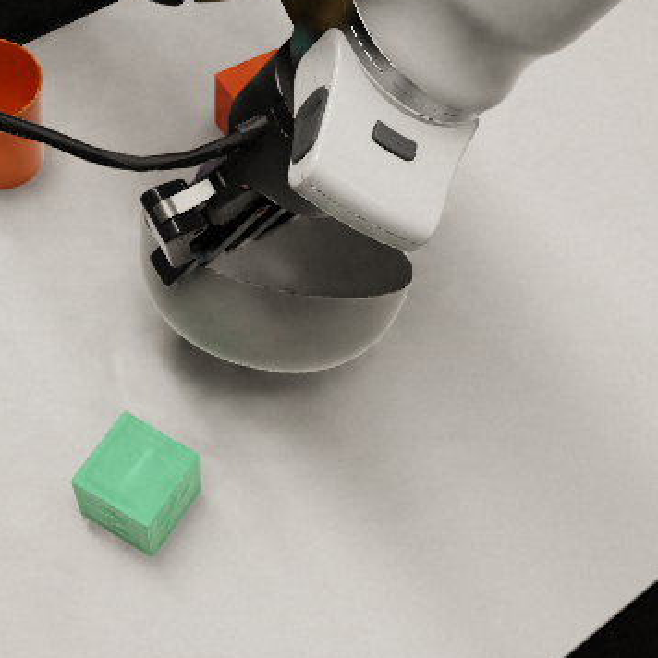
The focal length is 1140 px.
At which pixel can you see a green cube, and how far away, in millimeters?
[159, 472], 671 millimeters

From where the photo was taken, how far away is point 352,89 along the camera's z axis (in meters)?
0.460

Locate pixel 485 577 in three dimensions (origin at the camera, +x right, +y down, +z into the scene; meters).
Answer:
(0.097, 0.155, 0.710)

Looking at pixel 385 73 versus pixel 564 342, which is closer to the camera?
pixel 385 73

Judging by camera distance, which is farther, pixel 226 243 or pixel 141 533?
pixel 141 533

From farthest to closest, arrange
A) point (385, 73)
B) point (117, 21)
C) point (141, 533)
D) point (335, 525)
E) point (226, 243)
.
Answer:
1. point (117, 21)
2. point (335, 525)
3. point (141, 533)
4. point (226, 243)
5. point (385, 73)

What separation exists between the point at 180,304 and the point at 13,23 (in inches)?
16.78

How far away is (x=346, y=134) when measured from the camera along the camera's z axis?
0.455 metres

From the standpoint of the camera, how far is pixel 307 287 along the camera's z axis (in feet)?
2.577

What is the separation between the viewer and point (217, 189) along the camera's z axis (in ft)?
1.796

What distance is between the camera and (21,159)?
0.802 m

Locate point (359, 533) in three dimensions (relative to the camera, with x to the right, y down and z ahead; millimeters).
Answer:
(19, 129, 718)

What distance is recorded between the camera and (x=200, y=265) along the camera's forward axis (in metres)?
0.634

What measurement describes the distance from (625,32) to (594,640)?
81.9 cm

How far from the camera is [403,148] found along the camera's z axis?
0.467 meters

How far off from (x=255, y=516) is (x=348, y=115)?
33.6 centimetres

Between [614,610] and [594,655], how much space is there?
792 mm

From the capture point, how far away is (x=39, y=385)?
0.752 m
